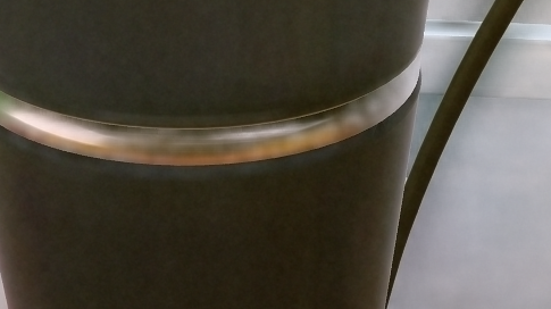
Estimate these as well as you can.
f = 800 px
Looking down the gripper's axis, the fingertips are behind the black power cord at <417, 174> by 11.0 centimeters.
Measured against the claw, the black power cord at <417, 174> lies right.
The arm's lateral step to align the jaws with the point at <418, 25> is 2.9 centimeters to the right.
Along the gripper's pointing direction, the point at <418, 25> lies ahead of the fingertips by 2.4 centimeters.
